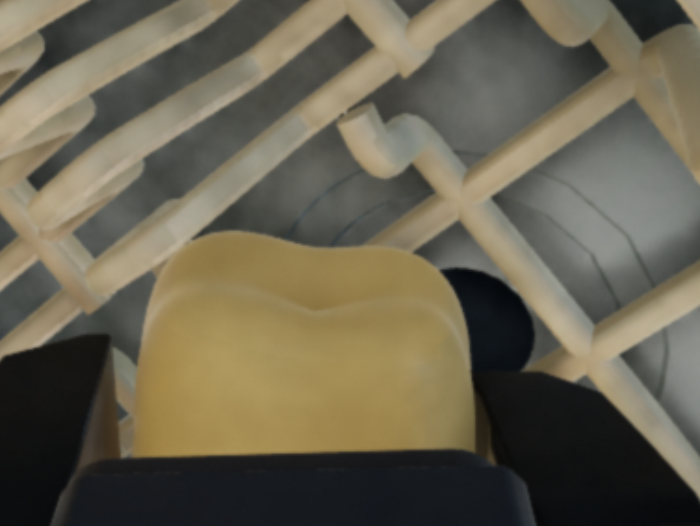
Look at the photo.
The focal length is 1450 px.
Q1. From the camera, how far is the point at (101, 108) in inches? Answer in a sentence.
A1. The depth is 7.2 inches.

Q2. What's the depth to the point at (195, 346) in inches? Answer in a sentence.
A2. The depth is 5.4 inches.

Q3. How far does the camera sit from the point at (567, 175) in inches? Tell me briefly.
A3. 6.8 inches or so.

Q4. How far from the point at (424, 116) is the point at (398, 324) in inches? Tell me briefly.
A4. roughly 1.6 inches

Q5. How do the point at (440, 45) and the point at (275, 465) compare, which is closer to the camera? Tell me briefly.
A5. Closer: the point at (275, 465)

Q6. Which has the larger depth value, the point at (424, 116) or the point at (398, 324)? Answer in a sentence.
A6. That would be the point at (424, 116).

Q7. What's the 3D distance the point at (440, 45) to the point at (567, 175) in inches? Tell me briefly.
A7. Looks like 0.8 inches.

